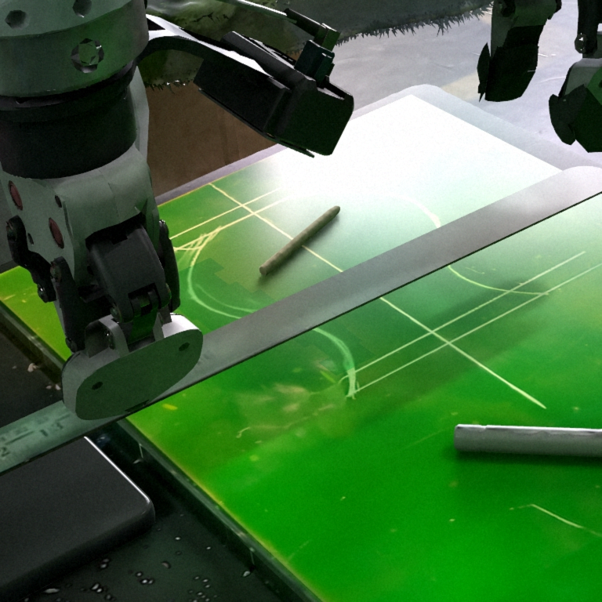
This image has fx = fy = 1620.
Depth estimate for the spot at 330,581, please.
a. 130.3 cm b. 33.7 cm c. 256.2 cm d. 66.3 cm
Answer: d.
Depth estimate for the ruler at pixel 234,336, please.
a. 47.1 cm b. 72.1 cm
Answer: b.
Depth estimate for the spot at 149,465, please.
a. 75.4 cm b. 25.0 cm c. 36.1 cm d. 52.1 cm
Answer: a.
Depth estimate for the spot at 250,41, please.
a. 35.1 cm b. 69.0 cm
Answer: b.
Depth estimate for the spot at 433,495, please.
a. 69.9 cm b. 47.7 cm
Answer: a.
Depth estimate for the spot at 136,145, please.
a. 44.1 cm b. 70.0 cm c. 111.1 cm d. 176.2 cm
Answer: c.
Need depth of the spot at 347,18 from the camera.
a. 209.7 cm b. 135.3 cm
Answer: b.
